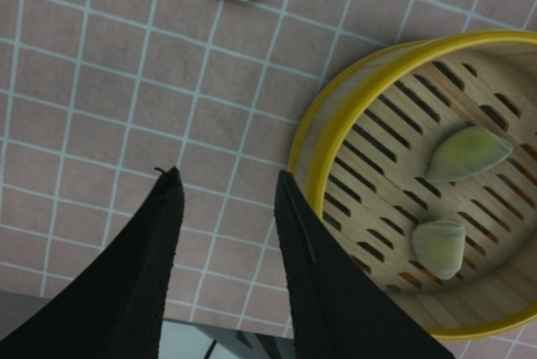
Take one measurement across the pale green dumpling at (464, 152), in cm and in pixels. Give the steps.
Real span ≈ 3.1 cm
Endpoints: (455, 134), (475, 174)
Span in the image = sqrt((475 - 455)^2 + (174 - 134)^2) = 45 px
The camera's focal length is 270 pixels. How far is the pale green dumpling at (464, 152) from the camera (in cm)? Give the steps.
Distance from the camera = focal length * real span / span in the image = 270 * 3.1 / 45 = 18.6 cm
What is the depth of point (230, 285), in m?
0.259
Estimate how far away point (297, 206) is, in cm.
8.9
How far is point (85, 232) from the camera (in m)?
0.244
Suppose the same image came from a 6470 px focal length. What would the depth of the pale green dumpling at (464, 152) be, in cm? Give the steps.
Distance from the camera = focal length * real span / span in the image = 6470 * 3.1 / 45 = 445.7 cm
